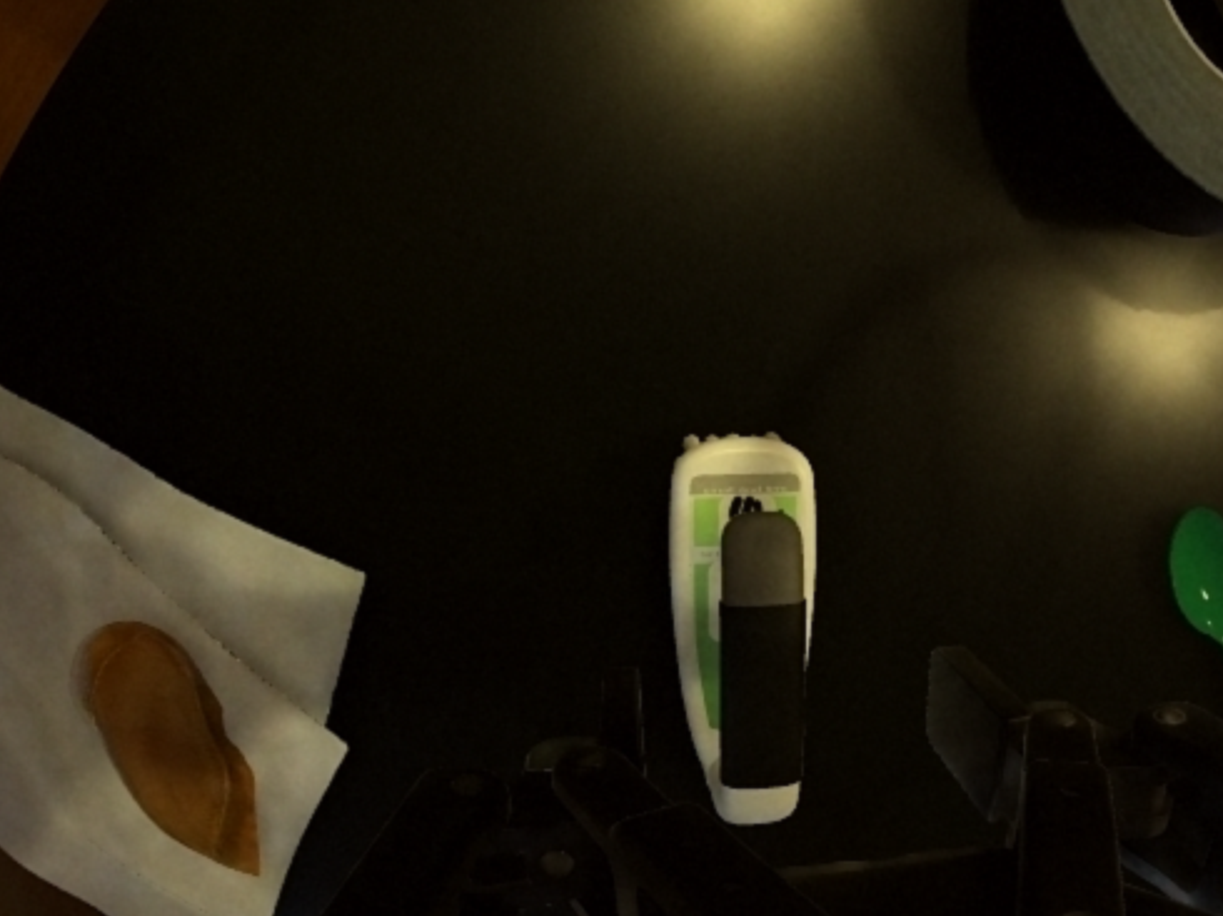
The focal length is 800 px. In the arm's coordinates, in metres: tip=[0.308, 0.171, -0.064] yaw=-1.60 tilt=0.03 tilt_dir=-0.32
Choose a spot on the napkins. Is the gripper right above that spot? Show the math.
Napkins: pixel (263, 597)
Going straight down, the gripper lands at: (775, 668)
Offset right in the picture ≈ -0.151 m
Offset up in the picture ≈ 0.000 m
Picture right, in the arm's axes = (cos(yaw), sin(yaw)) = (cos(-1.60), sin(-1.60)) = (-0.029, -1.000)
Picture up, in the arm's axes = (-sin(yaw), cos(yaw)) = (1.000, -0.029)
Move = offset right * picture right + offset up * picture up = -0.151 * (-0.029, -1.000) + 0.000 * (1.000, -0.029) = (0.004, 0.151) m
Goal = tip + move = (0.308, 0.171) + (0.004, 0.151) = (0.312, 0.322) m
Length of the move = sqrt(0.004^2 + 0.151^2) = 0.151 m
Lined up (within 0.02 m)? 0.151 >= 0.02, so no
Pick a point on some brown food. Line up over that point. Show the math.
Brown food: pixel (155, 680)
Going straight down, the gripper lands at: (775, 668)
Offset right in the picture ≈ -0.197 m
Offset up in the picture ≈ -0.031 m
Picture right, in the arm's axes = (cos(yaw), sin(yaw)) = (cos(-1.60), sin(-1.60)) = (-0.029, -1.000)
Picture up, in the arm's axes = (-sin(yaw), cos(yaw)) = (1.000, -0.029)
Move = offset right * picture right + offset up * picture up = -0.197 * (-0.029, -1.000) + (-0.031) * (1.000, -0.029) = (-0.025, 0.198) m
Goal = tip + move = (0.308, 0.171) + (-0.025, 0.198) = (0.283, 0.369) m
Length of the move = sqrt((-0.025)^2 + 0.198^2) = 0.200 m
Lined up before the move (within 0.02 m)? 0.200 >= 0.02, so no
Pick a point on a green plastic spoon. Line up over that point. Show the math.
Green plastic spoon: pixel (1219, 580)
Going straight down, the gripper lands at: (775, 668)
Offset right in the picture ≈ 0.181 m
Offset up in the picture ≈ -0.011 m (as if seen from straight overhead; perspective puts the point's pixel above the landing spot)
Picture right, in the arm's axes = (cos(yaw), sin(yaw)) = (cos(-1.60), sin(-1.60)) = (-0.029, -1.000)
Picture up, in the arm's axes = (-sin(yaw), cos(yaw)) = (1.000, -0.029)
Move = offset right * picture right + offset up * picture up = 0.181 * (-0.029, -1.000) + (-0.011) * (1.000, -0.029) = (-0.016, -0.181) m
Goal = tip + move = (0.308, 0.171) + (-0.016, -0.181) = (0.292, -0.010) m
Length of the move = sqrt((-0.016)^2 + (-0.181)^2) = 0.182 m
Lined up before the move (within 0.02 m)? 0.182 >= 0.02, so no
